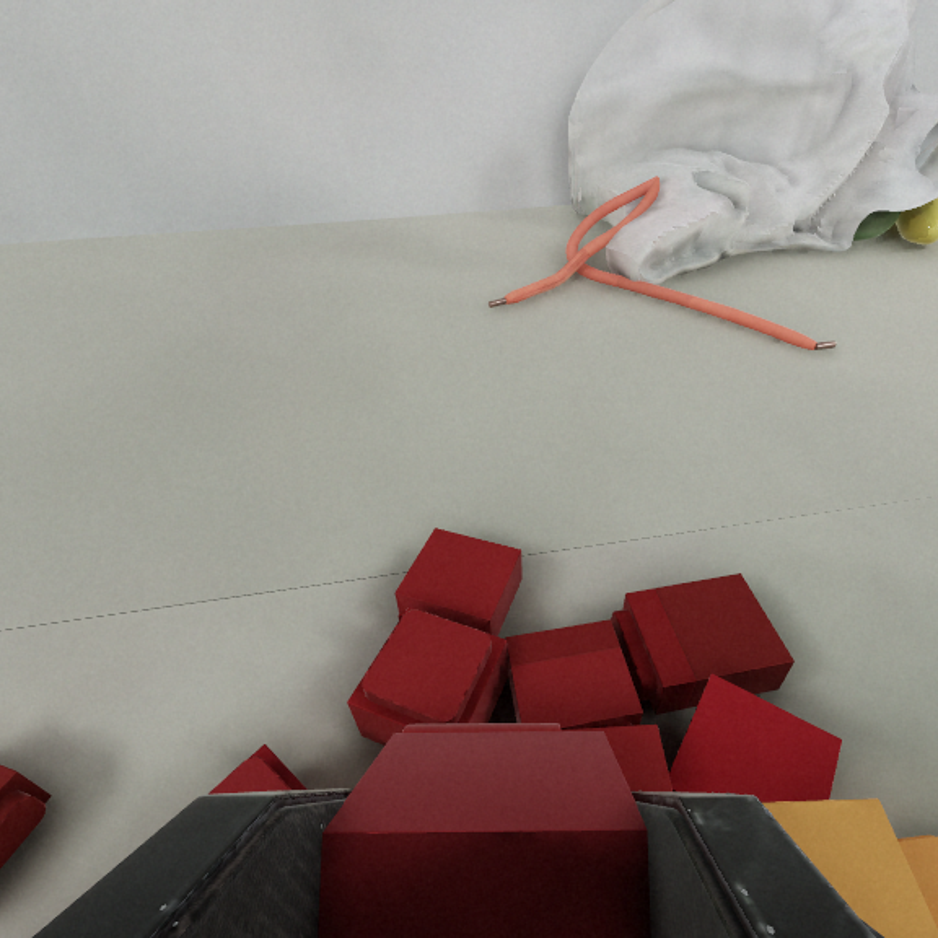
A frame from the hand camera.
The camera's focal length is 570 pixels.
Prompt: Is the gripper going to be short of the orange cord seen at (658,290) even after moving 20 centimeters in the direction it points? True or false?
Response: true

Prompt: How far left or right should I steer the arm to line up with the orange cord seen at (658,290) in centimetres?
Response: 8.8 centimeters right

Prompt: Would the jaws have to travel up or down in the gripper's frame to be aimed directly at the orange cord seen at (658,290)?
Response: up

